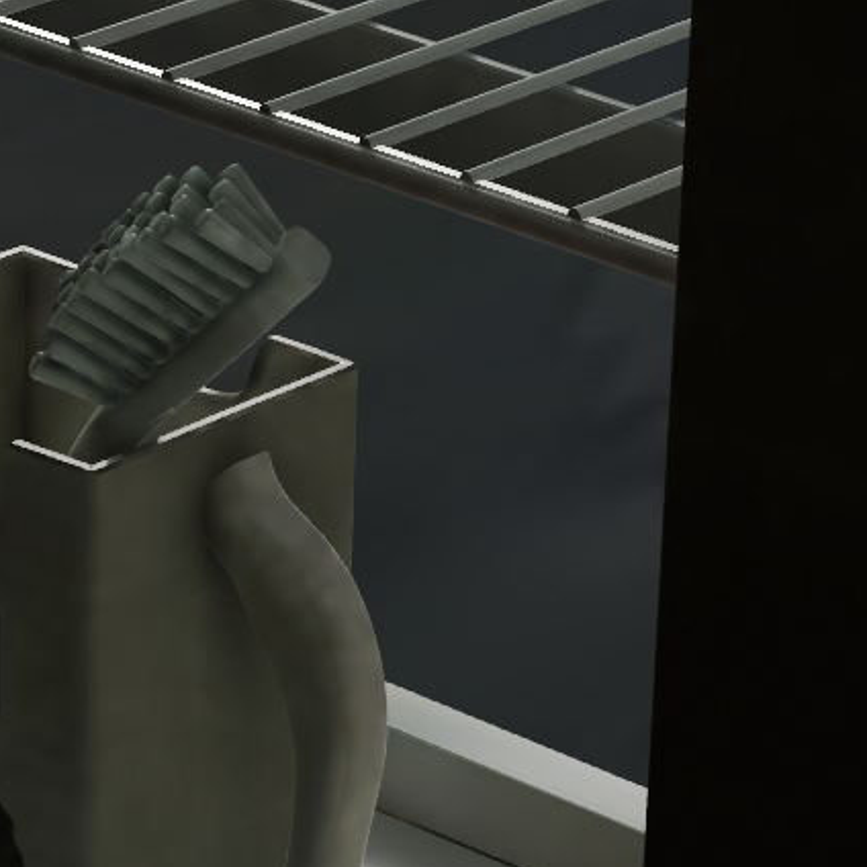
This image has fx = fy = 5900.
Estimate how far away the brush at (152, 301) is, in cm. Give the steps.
Actual size ≈ 4.1 cm
Edge pixels: (99, 241), (216, 374)
Size in pixels = √((216 − 99)² + (374 − 241)²) = 177 px
Distance from the camera = focal length × actual size / size in pixels = 5900 × 4.1 / 177 = 136.7 cm
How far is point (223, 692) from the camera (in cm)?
138.3
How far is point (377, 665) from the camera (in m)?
1.348
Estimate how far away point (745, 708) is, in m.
0.876
